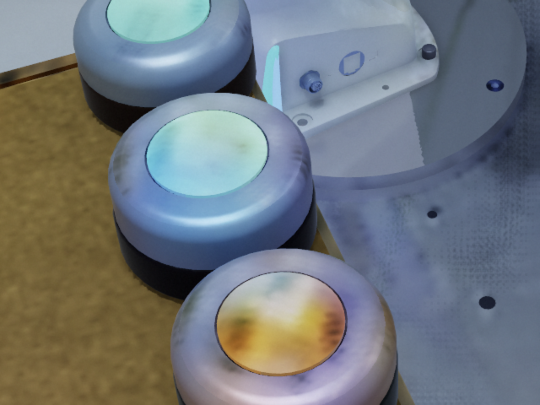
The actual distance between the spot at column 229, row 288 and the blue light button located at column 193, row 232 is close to 2.8 centimetres.
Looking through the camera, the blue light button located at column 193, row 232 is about 45.8 centimetres away.
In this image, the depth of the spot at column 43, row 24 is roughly 76.3 centimetres.
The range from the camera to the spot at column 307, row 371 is 41.6 centimetres.
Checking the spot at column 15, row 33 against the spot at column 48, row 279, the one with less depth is the spot at column 48, row 279.
